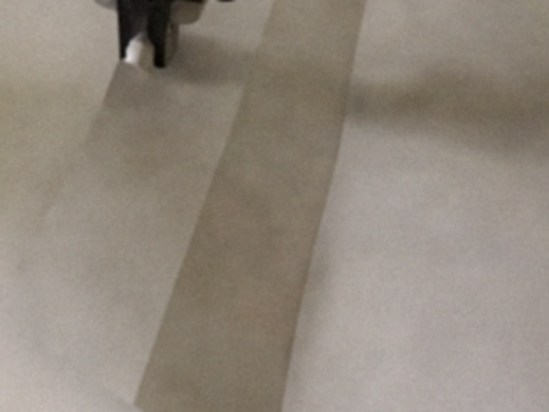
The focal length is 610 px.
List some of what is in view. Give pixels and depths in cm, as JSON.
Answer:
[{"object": "paper towel", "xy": [367, 348], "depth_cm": 21.6}]

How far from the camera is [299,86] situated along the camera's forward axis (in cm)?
26.9

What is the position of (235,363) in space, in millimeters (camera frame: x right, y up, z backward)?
(-13, -49, -193)

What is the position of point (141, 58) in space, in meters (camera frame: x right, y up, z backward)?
(-0.050, 0.056, -0.223)

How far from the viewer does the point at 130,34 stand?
0.226 meters

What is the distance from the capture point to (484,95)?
29.9 centimetres

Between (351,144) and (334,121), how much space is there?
13 mm

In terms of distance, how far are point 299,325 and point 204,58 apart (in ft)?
0.380

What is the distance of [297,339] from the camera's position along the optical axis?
213 mm

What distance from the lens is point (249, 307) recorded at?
0.207 m

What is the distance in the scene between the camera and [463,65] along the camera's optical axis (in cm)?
31.2

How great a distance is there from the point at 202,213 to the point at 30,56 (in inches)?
5.63

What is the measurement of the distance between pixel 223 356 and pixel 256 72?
124 mm

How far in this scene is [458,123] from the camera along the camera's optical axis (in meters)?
0.281

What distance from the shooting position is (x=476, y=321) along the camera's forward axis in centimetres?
22.9
